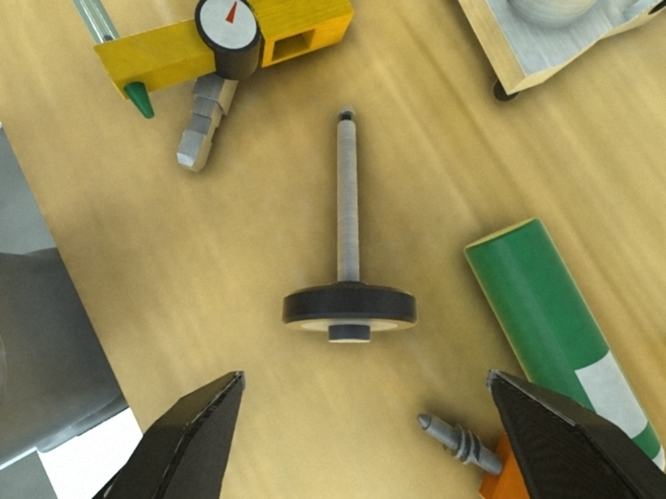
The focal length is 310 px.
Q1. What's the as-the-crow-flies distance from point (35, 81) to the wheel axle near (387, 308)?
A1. About 19.1 centimetres.

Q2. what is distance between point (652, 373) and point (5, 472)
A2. About 131.1 centimetres.

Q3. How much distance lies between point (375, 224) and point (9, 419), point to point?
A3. About 15.3 centimetres.

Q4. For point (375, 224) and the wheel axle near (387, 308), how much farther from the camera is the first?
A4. About 5.0 centimetres.

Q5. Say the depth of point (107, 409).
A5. About 16.2 centimetres.

